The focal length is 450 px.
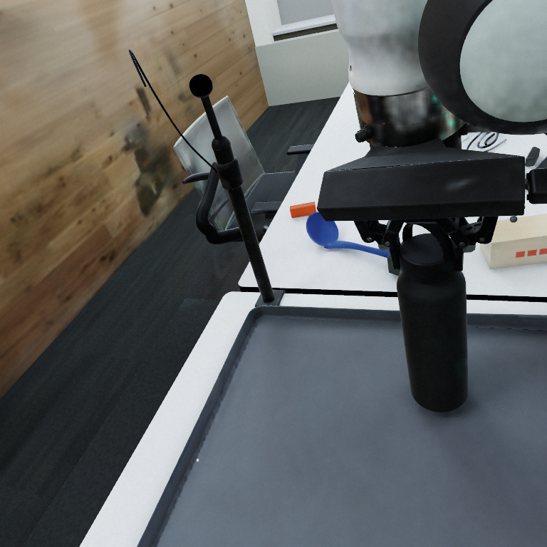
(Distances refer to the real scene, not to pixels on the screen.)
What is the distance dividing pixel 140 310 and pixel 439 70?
7.163 ft

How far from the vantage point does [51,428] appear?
5.801 feet

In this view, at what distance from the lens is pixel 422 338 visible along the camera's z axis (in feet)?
1.700

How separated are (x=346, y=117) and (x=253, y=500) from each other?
1.353 meters

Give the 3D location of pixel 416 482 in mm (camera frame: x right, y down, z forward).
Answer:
(172, 252, 542)

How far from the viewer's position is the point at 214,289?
2.243 metres

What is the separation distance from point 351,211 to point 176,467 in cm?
45.6

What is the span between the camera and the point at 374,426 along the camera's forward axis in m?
0.612

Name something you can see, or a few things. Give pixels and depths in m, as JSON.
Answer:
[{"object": "black flask", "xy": [444, 378], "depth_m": 0.548}, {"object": "orange block", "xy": [306, 208], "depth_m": 1.102}]

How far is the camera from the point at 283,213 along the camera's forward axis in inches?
45.44

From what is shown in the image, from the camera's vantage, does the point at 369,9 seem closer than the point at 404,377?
Yes

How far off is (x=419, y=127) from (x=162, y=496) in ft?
1.746

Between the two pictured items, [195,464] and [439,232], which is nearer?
[439,232]

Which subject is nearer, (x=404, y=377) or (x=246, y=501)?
(x=246, y=501)

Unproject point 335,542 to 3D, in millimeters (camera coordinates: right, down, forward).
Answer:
(70, 306, 511)

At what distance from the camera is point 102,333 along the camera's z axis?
2171 mm

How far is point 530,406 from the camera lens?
0.584 m

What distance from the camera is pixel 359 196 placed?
333 millimetres
